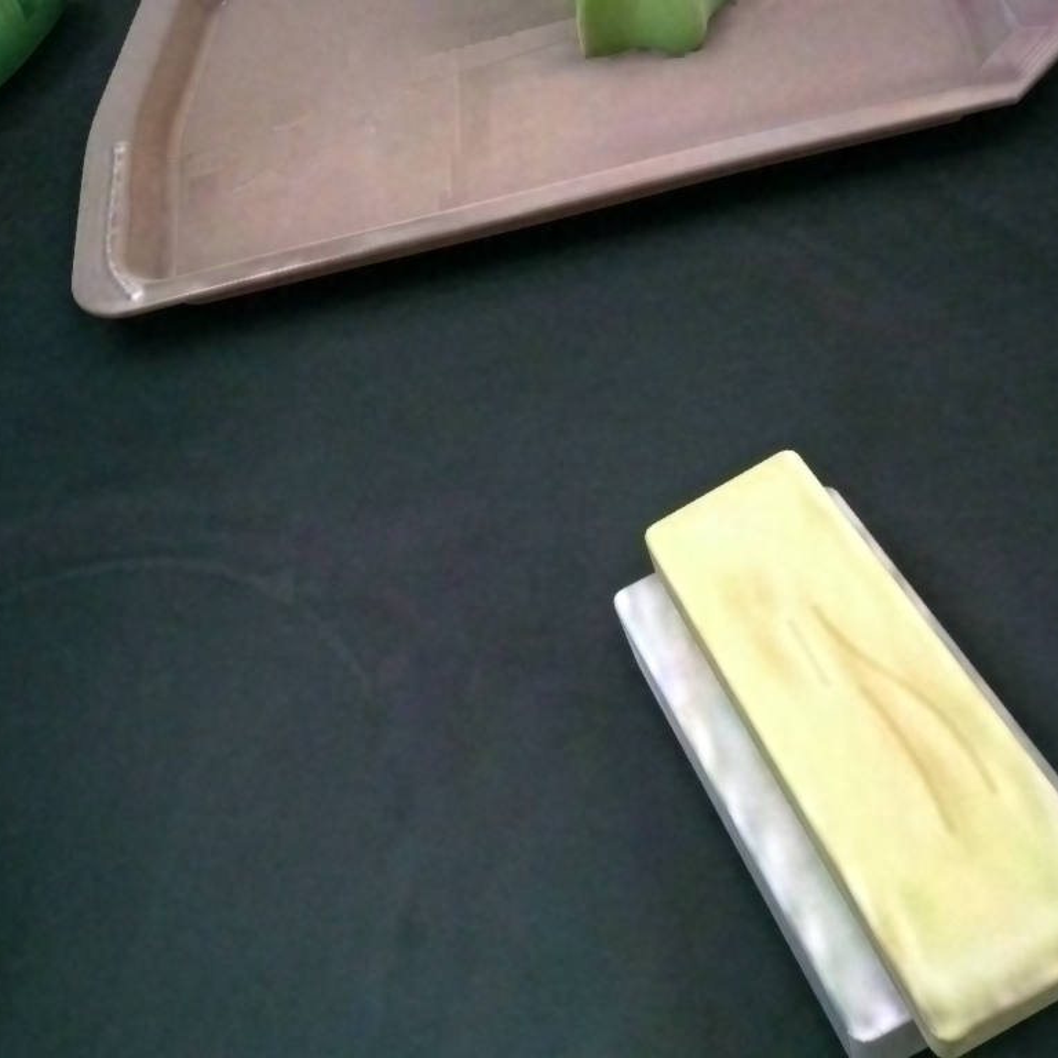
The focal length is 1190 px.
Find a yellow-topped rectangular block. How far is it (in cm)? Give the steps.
Location: (912, 769)
Endpoints: (745, 471), (1052, 1002)
Span in pixels = sqrt((1052 - 745)^2 + (1002 - 471)^2) = 613 px
Actual span: about 7.4 cm
Distance = focal length * actual span / span in pixels = 1190 * 7.4 / 613 = 14.4 cm
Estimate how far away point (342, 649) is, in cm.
20.2
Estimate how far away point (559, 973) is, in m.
0.16
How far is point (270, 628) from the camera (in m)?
0.21
